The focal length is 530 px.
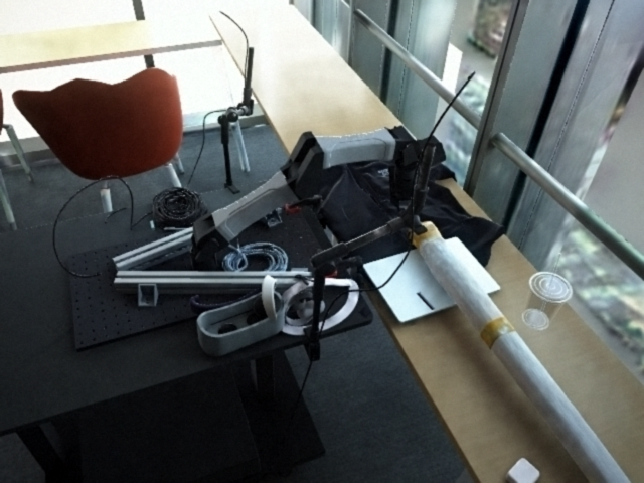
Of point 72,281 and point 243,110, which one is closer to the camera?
point 72,281

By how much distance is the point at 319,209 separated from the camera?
158.5 cm

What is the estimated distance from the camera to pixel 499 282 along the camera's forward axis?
1.383 metres

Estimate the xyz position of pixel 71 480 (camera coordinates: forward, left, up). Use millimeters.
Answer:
(1561, 739, -707)

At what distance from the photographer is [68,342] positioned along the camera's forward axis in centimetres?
114.7

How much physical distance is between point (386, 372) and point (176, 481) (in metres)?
0.843

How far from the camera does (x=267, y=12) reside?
9.091ft

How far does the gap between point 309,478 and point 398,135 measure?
1129 mm

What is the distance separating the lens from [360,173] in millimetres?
1677

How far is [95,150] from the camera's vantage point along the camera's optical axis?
7.387 feet

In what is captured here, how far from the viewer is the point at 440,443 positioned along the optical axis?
1786 millimetres

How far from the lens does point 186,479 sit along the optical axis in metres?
1.488

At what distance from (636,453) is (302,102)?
1574mm

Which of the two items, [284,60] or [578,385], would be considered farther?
[284,60]

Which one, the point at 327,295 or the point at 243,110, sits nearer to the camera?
the point at 327,295

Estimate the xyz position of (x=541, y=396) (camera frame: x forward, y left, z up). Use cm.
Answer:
(105.5, -43.9, -31.1)

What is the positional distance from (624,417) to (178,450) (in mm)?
1169
